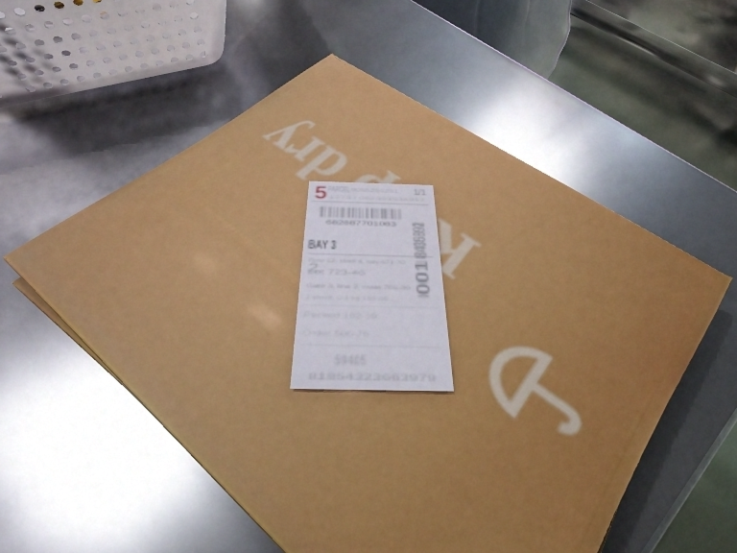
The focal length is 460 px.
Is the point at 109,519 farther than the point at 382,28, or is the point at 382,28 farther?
the point at 382,28

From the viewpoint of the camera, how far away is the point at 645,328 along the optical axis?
0.241 meters

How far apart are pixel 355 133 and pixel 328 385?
175 millimetres

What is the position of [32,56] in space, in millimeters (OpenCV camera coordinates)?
(-242, -159, 334)

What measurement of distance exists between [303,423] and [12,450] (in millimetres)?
150

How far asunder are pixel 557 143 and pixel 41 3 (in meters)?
0.378

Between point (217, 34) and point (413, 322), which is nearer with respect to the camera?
point (413, 322)

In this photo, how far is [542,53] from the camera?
35.97 inches

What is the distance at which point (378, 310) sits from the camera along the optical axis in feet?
0.778

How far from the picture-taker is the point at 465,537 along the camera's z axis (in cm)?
18.6

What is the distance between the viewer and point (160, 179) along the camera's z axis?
0.280m

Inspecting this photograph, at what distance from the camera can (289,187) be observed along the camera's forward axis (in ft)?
0.925

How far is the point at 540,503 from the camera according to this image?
19.4 cm

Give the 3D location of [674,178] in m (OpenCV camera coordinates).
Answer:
(0.233, -0.075, 0.353)

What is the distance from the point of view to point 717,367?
0.269 metres

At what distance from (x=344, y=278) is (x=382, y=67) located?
0.252 m

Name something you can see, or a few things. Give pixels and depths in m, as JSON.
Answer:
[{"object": "white shipping label", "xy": [402, 337], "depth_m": 0.230}]

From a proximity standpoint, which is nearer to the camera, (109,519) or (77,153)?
(109,519)
